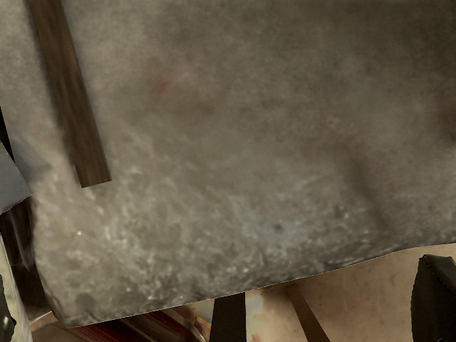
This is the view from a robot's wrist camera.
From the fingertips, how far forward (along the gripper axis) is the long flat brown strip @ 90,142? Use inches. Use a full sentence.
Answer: The approach-axis offset between the TCP and the long flat brown strip @ 90,142 is 10 inches.
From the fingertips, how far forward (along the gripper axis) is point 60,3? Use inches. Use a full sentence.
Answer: The approach-axis offset between the TCP and point 60,3 is 11 inches.
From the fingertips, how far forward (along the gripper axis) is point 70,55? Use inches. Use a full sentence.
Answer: The approach-axis offset between the TCP and point 70,55 is 11 inches.
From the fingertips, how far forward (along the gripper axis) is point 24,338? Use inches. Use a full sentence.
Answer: The approach-axis offset between the TCP and point 24,338 is 8 inches.
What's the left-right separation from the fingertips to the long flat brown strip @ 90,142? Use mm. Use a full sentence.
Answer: The left/right gap between the gripper fingers and the long flat brown strip @ 90,142 measures 91 millimetres left.
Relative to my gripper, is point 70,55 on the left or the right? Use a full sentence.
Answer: Point 70,55 lies to the gripper's left.
